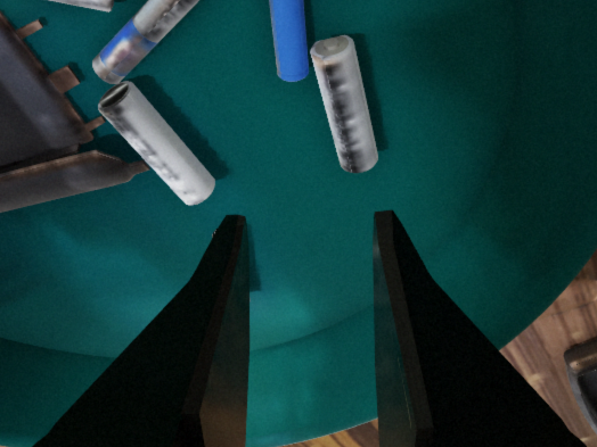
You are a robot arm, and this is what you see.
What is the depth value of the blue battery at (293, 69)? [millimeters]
220 mm.
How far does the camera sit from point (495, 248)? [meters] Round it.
0.27 m.
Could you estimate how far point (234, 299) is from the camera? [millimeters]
142 mm.
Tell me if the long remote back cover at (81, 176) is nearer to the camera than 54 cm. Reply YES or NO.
YES.
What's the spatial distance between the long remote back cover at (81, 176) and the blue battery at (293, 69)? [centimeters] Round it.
9 cm.
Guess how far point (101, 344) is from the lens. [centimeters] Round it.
34 cm.
